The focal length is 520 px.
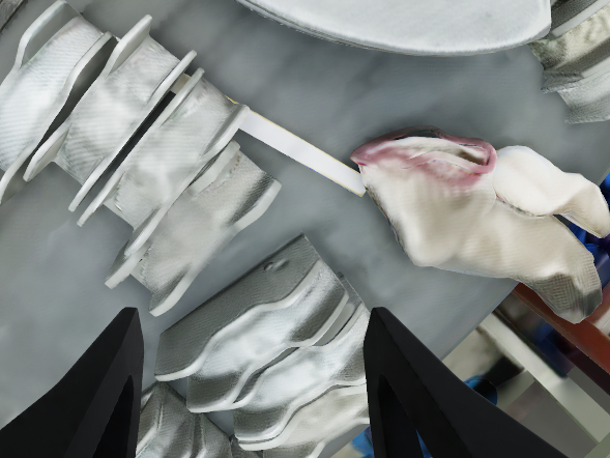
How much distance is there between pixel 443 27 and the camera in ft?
0.658

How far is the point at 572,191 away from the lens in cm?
27.4

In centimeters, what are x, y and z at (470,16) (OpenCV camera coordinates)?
(7.2, -8.8, 20.1)

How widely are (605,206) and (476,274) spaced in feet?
0.315

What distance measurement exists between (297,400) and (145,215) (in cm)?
12.5

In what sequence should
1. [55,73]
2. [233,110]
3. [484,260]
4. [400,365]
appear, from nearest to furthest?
1. [400,365]
2. [55,73]
3. [233,110]
4. [484,260]

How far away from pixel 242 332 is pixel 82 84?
13.9cm

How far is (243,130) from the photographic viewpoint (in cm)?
26.2

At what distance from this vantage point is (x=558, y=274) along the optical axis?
0.293 m

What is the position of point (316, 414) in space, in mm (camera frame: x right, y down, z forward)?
(8, 101, 274)

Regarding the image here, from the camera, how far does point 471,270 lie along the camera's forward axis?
28.8 cm

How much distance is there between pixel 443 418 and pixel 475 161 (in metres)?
0.200

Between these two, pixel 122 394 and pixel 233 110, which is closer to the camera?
pixel 122 394

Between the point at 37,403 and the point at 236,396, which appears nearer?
the point at 37,403

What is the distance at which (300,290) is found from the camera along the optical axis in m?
0.235

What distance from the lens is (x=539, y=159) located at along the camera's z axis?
262mm

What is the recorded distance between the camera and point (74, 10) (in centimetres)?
20.9
